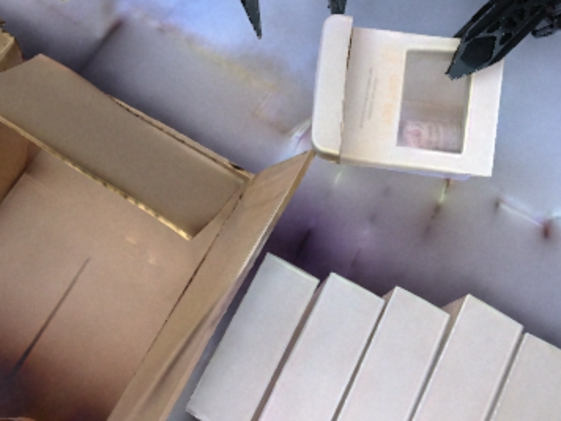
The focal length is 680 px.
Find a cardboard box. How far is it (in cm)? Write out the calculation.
Location: (402, 89)
Endpoints: (398, 168), (414, 33)
Apparent size = √((414 - 398)² + (168 - 33)²) = 136 px
True size ≈ 9.1 cm
Distance = focal length · true size / apparent size = 680 · 9.1 / 136 = 45.5 cm
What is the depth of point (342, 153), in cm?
45.5
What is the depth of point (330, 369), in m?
0.38
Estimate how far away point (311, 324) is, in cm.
38.8
